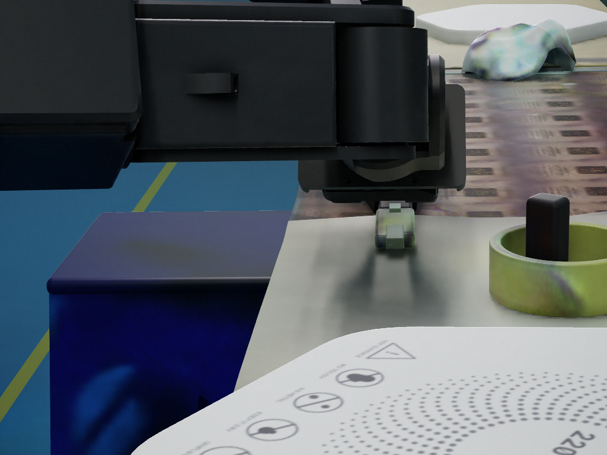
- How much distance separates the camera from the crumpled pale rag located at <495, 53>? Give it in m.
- 1.53 meters
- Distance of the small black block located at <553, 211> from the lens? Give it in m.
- 0.83 meters
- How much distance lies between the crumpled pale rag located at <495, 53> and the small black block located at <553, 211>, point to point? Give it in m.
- 0.72 meters
